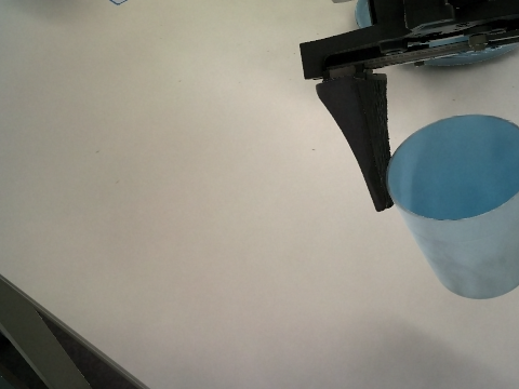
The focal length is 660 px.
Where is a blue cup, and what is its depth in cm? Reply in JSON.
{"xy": [489, 196], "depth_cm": 38.4}
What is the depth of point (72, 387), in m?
1.168
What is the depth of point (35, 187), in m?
0.563
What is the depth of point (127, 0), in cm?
77.7
